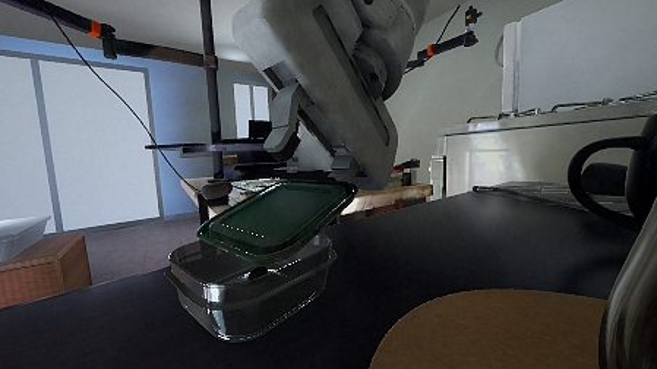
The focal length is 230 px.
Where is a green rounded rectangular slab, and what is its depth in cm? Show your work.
Position in the image: (281, 204)
Opposite edges: (225, 251), (349, 181)
Span in the image = sqrt((349 - 225)^2 + (251 - 181)^2) = 142 px
Actual span: about 9.6 cm
Depth = focal length * actual span / span in the image = 230 * 9.6 / 142 = 15.5 cm
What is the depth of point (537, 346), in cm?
9.1
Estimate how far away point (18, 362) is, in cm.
10.8
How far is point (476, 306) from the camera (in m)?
0.116
